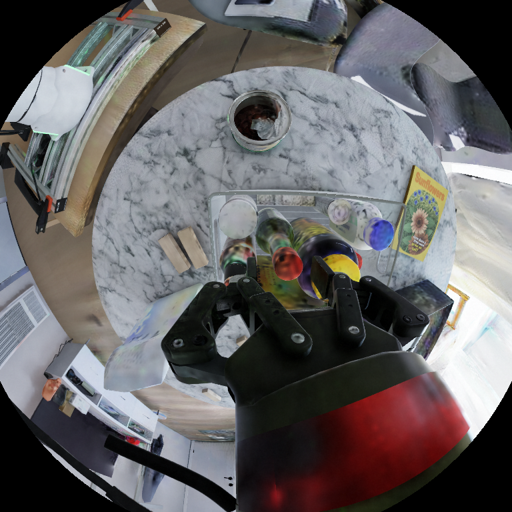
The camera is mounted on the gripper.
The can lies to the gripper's left.
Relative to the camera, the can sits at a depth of 252 mm.
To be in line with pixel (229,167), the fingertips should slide 58 mm to the left.
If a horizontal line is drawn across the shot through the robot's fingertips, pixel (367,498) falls below it.
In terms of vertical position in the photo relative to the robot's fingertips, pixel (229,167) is further up.
